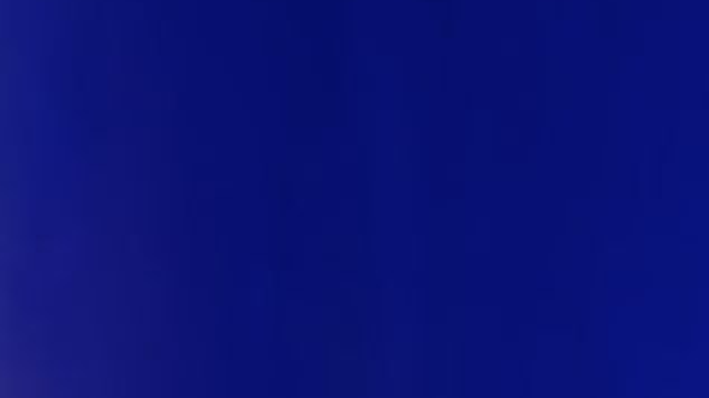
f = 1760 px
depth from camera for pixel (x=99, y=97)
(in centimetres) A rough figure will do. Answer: 4
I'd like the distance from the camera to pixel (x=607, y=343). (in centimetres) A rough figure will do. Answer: 4
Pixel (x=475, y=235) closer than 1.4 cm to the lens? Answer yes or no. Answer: No
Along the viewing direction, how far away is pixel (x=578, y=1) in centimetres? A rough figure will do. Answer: 3
